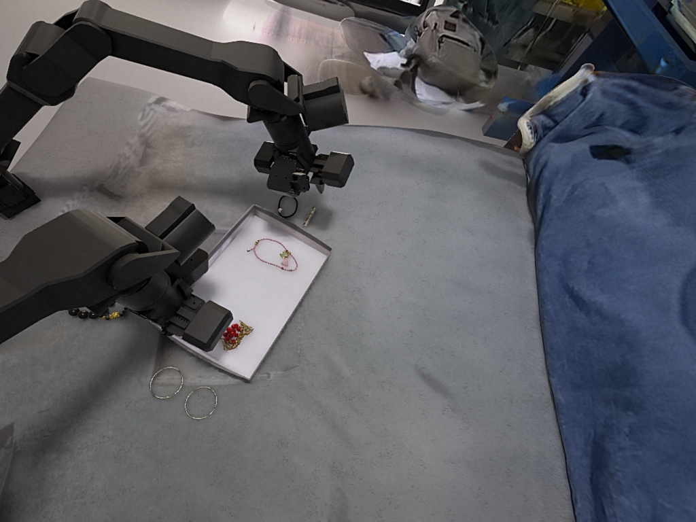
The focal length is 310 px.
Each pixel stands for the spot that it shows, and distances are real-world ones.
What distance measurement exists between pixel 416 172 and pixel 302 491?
748 mm

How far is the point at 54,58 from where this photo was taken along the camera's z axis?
347mm

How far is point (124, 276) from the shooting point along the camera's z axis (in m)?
0.279

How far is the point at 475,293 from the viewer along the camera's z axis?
74.8cm

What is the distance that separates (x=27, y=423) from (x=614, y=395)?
1.012m

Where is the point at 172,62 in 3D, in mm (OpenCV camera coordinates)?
(-215, -242, 381)

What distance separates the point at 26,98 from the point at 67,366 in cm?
39.7

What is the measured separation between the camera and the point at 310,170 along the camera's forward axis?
561mm

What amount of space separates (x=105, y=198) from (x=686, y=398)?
3.841 feet

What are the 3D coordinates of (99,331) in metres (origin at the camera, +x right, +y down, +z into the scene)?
(-0.429, 0.121, 0.537)

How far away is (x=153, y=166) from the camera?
0.701m

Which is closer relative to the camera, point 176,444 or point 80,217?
point 80,217

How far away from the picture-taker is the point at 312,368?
590 millimetres

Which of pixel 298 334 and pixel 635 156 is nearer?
pixel 298 334

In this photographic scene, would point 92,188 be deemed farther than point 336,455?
Yes

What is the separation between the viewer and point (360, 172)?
813 millimetres

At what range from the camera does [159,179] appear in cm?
69.3

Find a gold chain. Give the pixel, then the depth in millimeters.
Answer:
(226, 340), 559 millimeters
